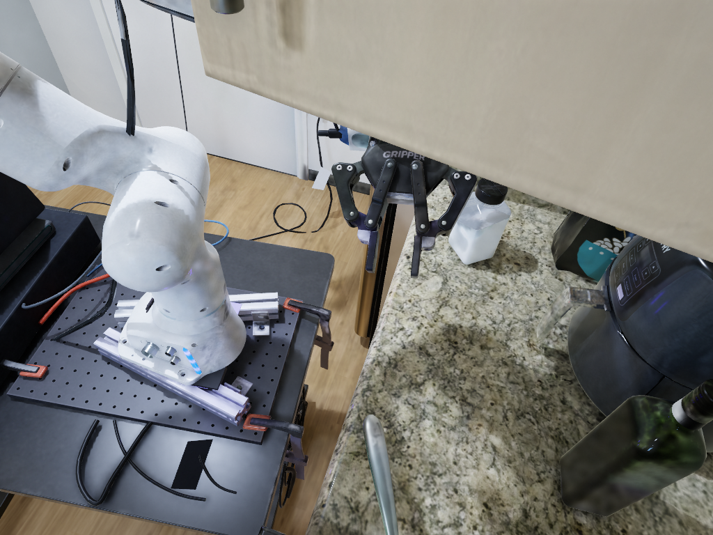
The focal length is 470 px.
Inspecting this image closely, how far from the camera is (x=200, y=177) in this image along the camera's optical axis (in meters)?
0.618

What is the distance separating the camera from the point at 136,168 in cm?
57.4

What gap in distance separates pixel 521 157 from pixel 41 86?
518 millimetres

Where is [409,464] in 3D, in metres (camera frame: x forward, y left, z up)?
(0.692, -0.079, -0.290)

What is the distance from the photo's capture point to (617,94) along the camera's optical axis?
0.492 feet

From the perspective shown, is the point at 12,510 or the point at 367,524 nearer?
the point at 367,524

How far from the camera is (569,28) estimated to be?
0.144 meters

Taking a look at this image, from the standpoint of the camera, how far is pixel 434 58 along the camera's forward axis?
171 millimetres

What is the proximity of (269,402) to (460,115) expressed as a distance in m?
0.754

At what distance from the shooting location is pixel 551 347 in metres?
0.839

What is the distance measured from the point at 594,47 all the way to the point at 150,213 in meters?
0.491

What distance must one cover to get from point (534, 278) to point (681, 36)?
85.6 cm

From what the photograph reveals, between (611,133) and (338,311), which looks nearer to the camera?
(611,133)

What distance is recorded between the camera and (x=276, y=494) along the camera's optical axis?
4.585 ft

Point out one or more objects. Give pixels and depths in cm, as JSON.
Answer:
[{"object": "dark glass bottle", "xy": [654, 451], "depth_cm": 49.9}]

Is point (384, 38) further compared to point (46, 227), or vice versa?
point (46, 227)

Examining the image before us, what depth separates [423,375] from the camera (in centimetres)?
78.8

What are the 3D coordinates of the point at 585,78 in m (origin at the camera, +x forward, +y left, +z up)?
(0.151, -0.074, 0.061)
